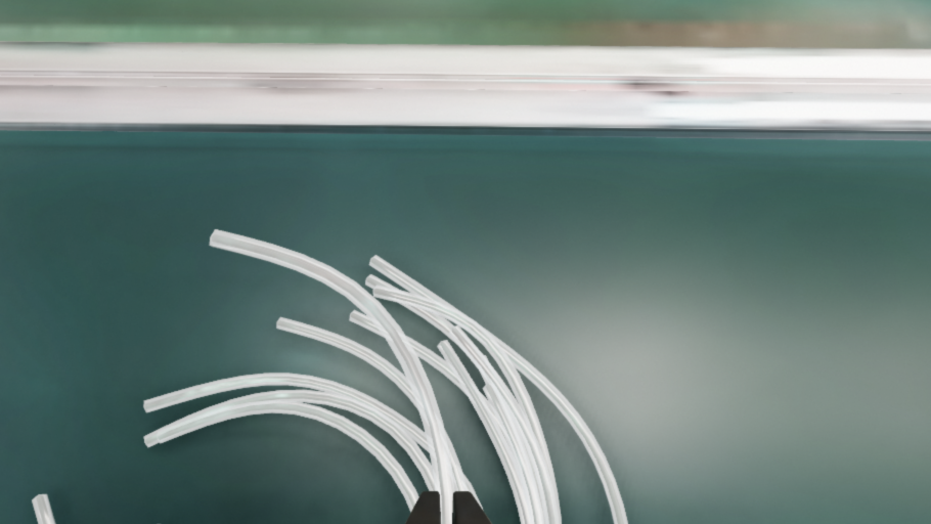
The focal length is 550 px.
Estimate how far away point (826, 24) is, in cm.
25.9
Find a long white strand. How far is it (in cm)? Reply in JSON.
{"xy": [402, 350], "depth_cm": 13.8}
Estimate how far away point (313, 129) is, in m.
0.235
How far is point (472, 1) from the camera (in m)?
0.264
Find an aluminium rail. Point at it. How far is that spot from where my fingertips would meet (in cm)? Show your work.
Where the fingertips would meet: pixel (442, 509), depth ≈ 12.7 cm
Aluminium rail: pixel (802, 102), depth ≈ 22.9 cm
Ahead = object depth − fingertip depth = 22.9 − 12.7 = 10.2 cm
Right of the fingertips ≈ 15.4 cm
Down from the fingertips ≈ -12.6 cm
Total distance = √(ahead² + right² + down²) = √(10.2² + 15.4² + (-12.6)²) = 22.4 cm
